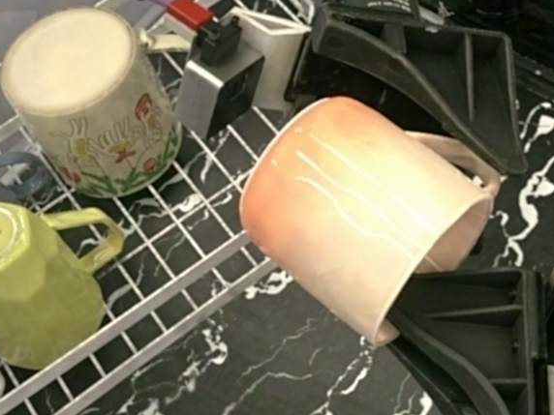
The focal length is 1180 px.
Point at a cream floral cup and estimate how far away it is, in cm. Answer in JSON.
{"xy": [93, 128], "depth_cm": 83.9}
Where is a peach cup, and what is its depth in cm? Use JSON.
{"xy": [370, 176], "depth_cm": 51.4}
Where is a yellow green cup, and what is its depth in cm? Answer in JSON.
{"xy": [41, 306], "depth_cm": 78.3}
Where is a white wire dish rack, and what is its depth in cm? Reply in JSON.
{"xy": [193, 320], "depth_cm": 83.3}
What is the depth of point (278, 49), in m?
0.618
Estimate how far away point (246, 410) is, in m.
0.858
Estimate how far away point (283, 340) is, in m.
0.887
